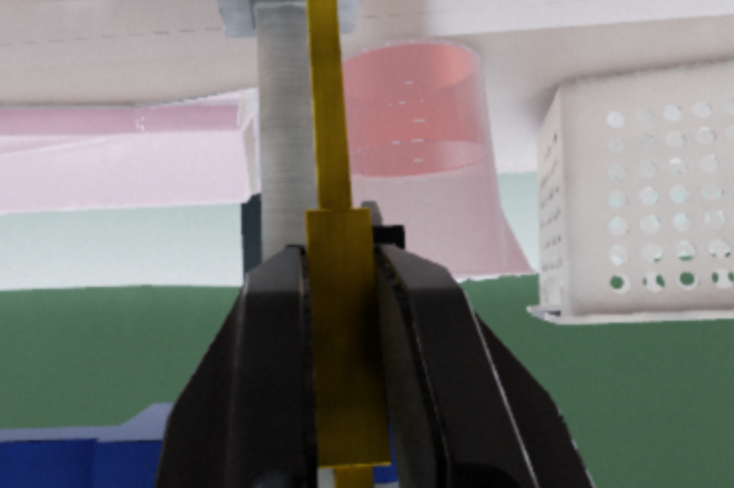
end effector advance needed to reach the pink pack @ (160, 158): 30 cm
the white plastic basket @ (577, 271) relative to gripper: right: 15 cm / down: 14 cm / forward: 18 cm
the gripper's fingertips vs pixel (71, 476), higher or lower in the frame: higher
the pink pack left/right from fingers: left: 9 cm
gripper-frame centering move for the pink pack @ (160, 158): left: 9 cm / down: 12 cm
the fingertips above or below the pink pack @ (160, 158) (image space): below
